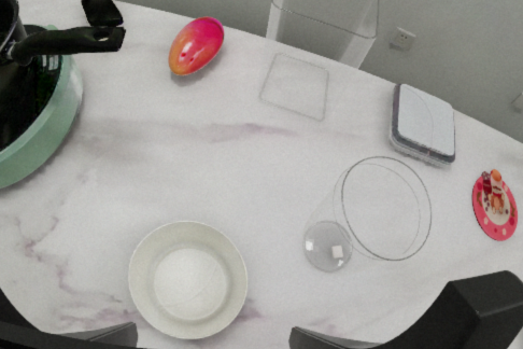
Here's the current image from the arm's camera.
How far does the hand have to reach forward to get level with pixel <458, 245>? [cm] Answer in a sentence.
The forward offset of pixel <458, 245> from the gripper's fingertips along the approach axis is 20.3 centimetres.
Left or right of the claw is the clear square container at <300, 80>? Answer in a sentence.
The lateral correction needed for the clear square container at <300, 80> is to the right.
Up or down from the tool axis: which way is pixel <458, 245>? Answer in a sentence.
In the gripper's own frame, pointing straight at pixel <458, 245> requires the gripper to move down.
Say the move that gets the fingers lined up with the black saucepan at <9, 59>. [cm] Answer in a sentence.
The gripper is lined up with the black saucepan at <9, 59> once it moves 24.4 centimetres to the left and 11.9 centimetres up.
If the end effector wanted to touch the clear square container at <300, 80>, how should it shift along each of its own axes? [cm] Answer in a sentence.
In the gripper frame, the offset from the fingertips to the clear square container at <300, 80> is 10.1 centimetres to the right, 7.5 centimetres up and 29.6 centimetres forward.
